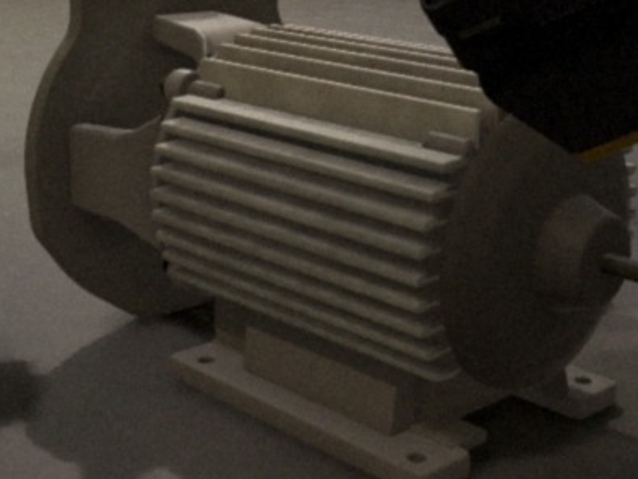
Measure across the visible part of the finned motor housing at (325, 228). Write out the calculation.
Physical size ≈ 19.7 cm
Edge pixels: (238, 408), (415, 44)
Apparent size = sqrt((415 - 238)^2 + (408 - 44)^2) = 405 px
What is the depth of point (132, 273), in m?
0.71
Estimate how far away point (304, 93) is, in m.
0.57
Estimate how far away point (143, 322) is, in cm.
72.6
